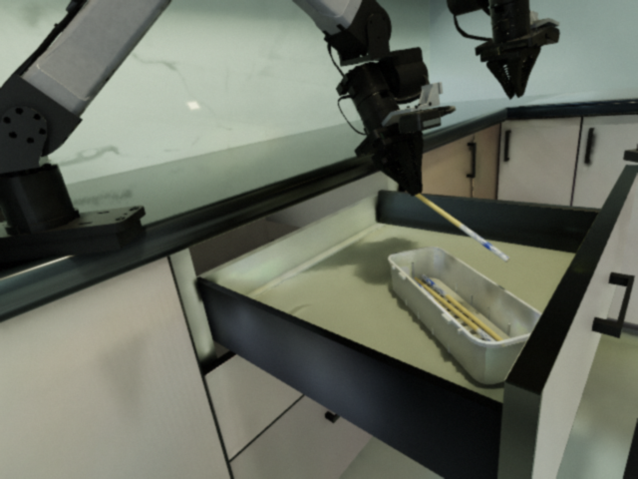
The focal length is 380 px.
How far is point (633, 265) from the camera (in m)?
1.29
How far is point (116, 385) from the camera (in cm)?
49.1
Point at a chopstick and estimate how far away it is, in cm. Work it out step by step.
Pixel: (473, 235)
Opposite edges: (416, 194), (508, 260)
Apparent span = √((508 - 416)² + (260 - 194)²) = 113 px
True span ≈ 15.8 cm
Depth = focal length · true span / apparent span = 380 · 15.8 / 113 = 53.1 cm
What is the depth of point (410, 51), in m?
0.58
